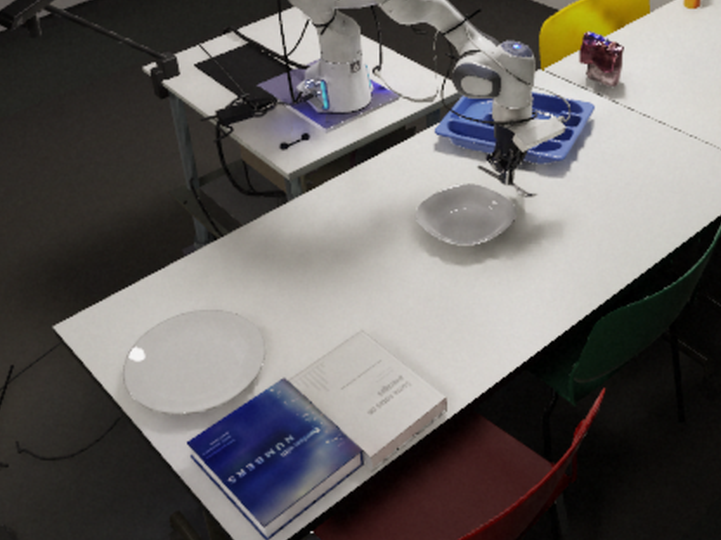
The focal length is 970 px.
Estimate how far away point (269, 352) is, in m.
1.93
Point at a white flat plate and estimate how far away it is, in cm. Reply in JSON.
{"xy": [212, 372], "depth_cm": 188.4}
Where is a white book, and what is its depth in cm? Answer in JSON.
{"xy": [383, 421], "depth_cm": 171.7}
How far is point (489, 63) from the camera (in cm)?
211.3
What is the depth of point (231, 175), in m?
3.01
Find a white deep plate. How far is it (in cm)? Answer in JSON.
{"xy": [460, 215], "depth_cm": 226.0}
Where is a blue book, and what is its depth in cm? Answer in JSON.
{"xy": [300, 450], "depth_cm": 167.4}
